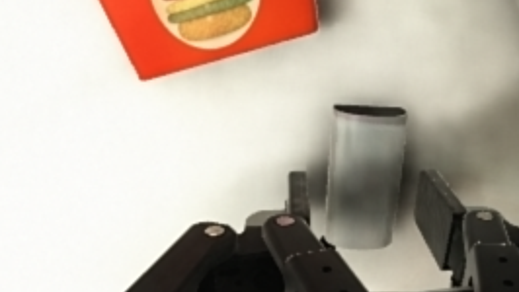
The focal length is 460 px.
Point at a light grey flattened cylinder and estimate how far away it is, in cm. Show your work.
Location: (352, 205)
Endpoints: (328, 174), (399, 181)
Apparent size = sqrt((399 - 328)**2 + (181 - 174)**2) = 71 px
Real size ~ 2.6 cm
Depth = focal length * real size / apparent size = 460 * 2.6 / 71 = 16.8 cm
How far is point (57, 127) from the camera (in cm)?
17.3
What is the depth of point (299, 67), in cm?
16.6
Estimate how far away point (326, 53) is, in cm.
16.5
